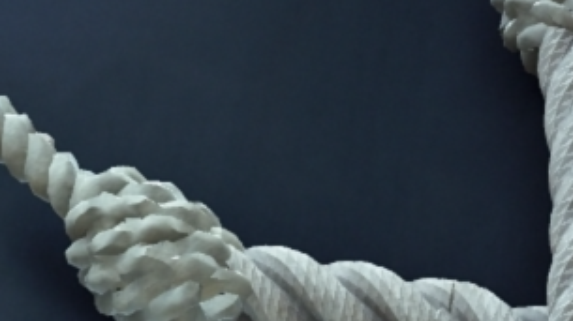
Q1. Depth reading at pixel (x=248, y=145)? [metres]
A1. approx. 0.360 metres

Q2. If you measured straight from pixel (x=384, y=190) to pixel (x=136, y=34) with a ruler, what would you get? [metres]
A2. approx. 0.045 metres

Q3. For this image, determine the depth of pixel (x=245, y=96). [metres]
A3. approx. 0.367 metres

